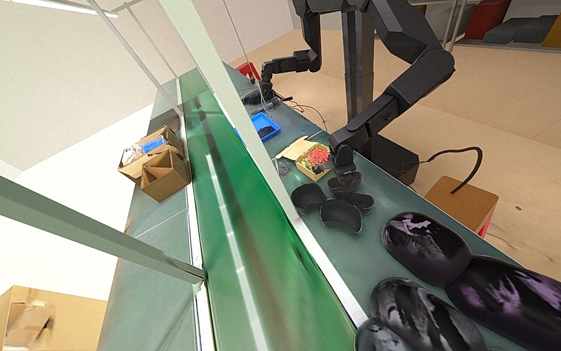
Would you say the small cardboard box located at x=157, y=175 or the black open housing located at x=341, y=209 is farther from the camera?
the small cardboard box
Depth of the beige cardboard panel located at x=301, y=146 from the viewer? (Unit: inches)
39 inches
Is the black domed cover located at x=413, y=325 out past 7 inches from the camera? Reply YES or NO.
YES
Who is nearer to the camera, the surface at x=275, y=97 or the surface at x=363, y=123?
the surface at x=363, y=123
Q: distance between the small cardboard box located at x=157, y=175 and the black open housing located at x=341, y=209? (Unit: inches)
47 inches
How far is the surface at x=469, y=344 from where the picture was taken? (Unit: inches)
14 inches
